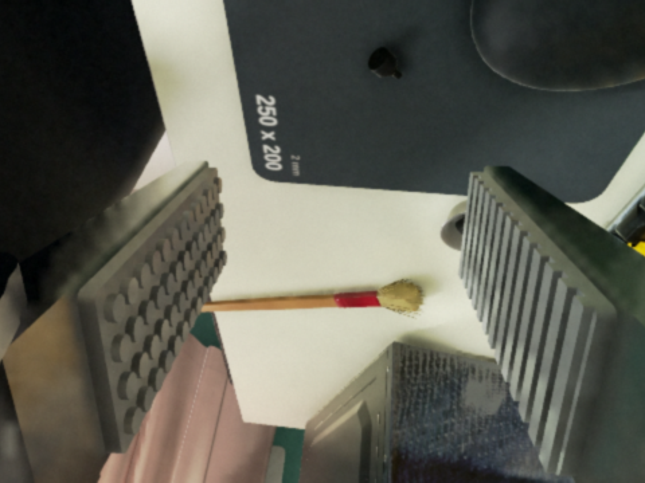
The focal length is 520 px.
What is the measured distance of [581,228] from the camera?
0.07 m

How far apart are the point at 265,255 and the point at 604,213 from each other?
222 mm

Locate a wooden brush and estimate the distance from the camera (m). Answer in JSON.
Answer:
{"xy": [403, 290], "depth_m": 0.389}

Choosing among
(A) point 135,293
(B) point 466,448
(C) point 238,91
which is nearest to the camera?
(A) point 135,293

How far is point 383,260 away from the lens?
0.38 metres

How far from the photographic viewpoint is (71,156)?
28.0cm

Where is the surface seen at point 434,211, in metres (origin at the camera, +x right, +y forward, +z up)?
(0.069, 0.322, 0.019)

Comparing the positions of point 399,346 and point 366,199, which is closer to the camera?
point 366,199

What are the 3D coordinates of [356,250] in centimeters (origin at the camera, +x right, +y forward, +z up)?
(2.4, 36.7, -0.6)

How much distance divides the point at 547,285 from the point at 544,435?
1.7 cm

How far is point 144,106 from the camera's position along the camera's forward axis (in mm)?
338

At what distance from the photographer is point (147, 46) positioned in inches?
9.54

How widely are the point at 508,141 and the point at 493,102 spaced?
2.8 cm

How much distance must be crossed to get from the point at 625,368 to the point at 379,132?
0.23 meters

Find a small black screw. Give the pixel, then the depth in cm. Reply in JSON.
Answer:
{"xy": [379, 65], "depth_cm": 22.3}

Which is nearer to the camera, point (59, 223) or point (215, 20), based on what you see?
point (215, 20)

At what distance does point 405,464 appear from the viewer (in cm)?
41.5

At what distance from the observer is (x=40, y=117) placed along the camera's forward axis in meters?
0.26

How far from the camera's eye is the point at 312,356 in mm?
539
